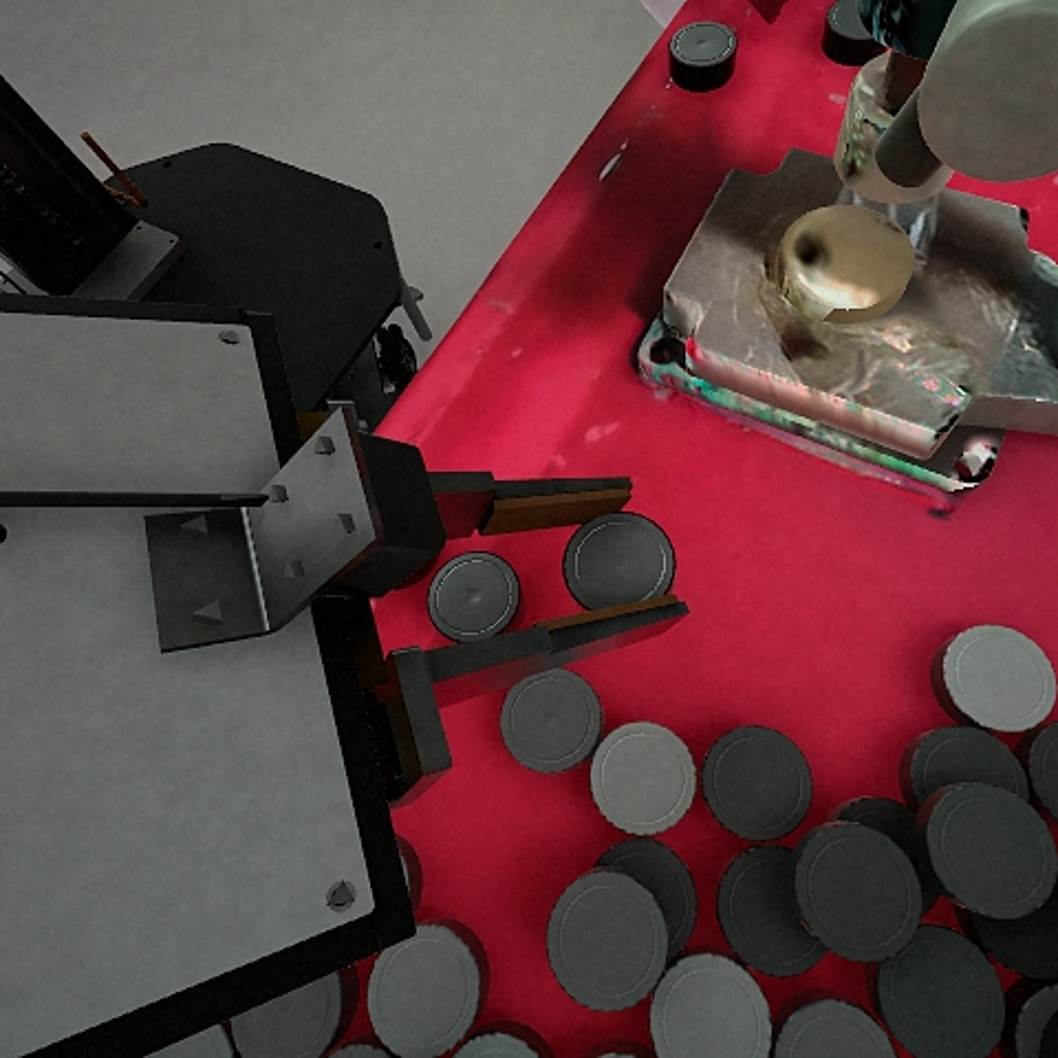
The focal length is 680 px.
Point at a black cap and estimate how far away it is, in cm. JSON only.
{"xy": [882, 907], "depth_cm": 18.6}
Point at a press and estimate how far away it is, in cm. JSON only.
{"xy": [801, 287], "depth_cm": 24.9}
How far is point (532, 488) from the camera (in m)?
0.190
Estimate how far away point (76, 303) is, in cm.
14.3
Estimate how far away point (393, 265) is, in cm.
86.4
